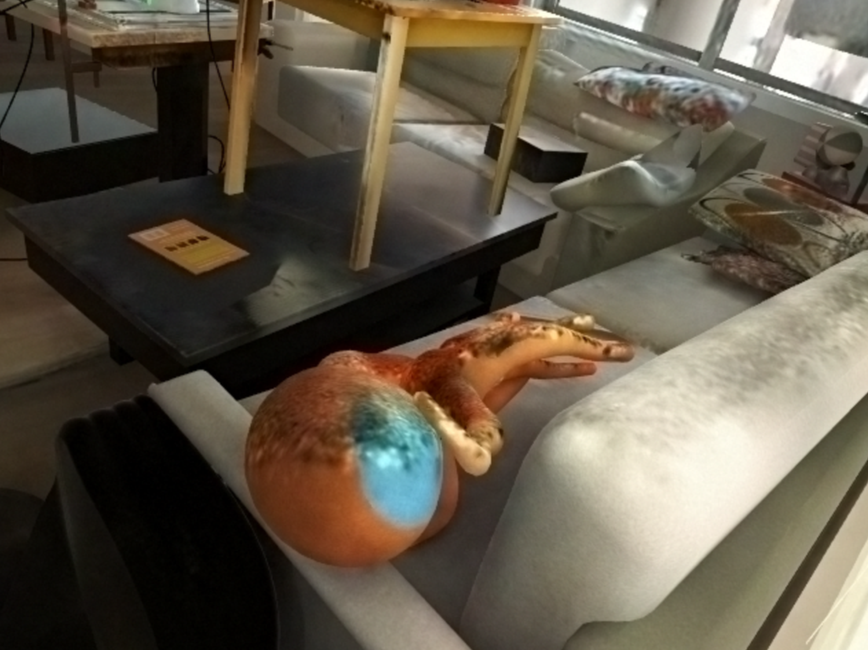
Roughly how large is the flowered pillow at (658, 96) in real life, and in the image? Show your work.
True size ≈ 66.9 cm
Endpoints: (576, 81), (741, 112)
Apparent size = √((741 - 576)² + (112 - 81)²) = 168 px
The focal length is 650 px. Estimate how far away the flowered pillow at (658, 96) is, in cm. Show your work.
Distance from the camera = focal length · true size / apparent size = 650 · 66.9 / 168 = 258.8 cm
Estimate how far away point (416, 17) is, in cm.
115.5
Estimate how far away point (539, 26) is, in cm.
156.2
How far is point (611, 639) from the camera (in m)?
0.521
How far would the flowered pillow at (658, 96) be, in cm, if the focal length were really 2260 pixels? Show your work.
Distance from the camera = focal length · true size / apparent size = 2260 · 66.9 / 168 = 900.0 cm
